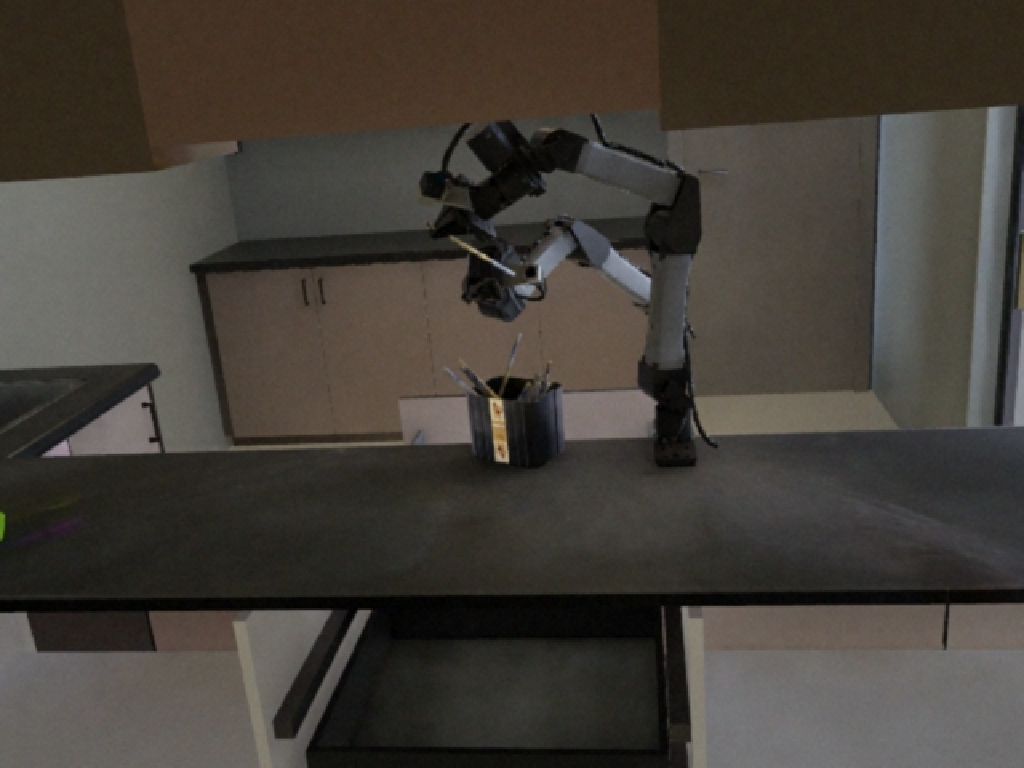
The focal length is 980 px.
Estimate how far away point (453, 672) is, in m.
1.825
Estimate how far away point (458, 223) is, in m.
1.561
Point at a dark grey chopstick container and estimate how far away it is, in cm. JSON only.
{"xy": [533, 426], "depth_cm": 167.2}
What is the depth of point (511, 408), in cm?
167.8
